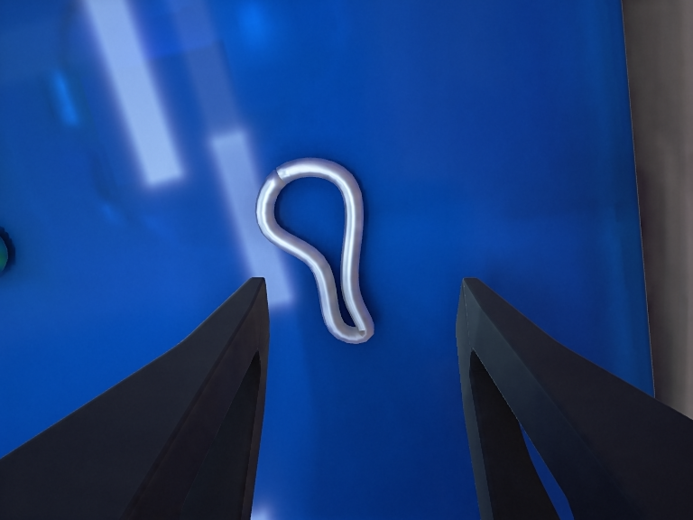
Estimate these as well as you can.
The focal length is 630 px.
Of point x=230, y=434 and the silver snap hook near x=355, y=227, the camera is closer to point x=230, y=434.
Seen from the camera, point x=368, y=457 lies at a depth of 161 mm.
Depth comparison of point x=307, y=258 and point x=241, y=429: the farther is point x=307, y=258.
